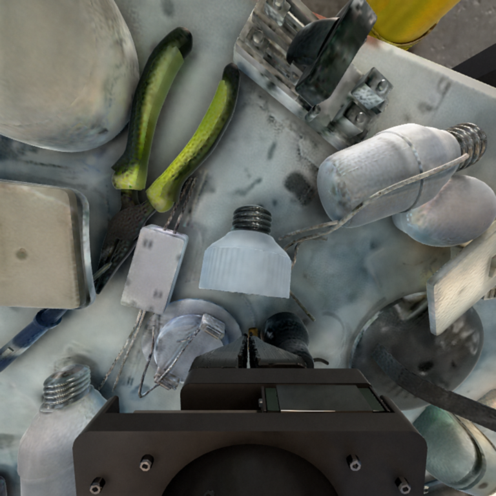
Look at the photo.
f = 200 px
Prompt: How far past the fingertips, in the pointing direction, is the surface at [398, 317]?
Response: 0.4 inches

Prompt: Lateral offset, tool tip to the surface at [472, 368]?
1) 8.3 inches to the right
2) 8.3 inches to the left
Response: 1

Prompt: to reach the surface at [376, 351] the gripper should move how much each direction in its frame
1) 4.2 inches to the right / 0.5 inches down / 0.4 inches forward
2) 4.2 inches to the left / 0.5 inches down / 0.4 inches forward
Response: 1

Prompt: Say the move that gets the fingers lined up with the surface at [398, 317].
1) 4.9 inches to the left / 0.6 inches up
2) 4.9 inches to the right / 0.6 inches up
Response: 2

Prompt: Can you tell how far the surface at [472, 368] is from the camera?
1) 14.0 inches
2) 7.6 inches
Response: 2

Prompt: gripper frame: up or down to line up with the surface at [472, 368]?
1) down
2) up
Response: 1

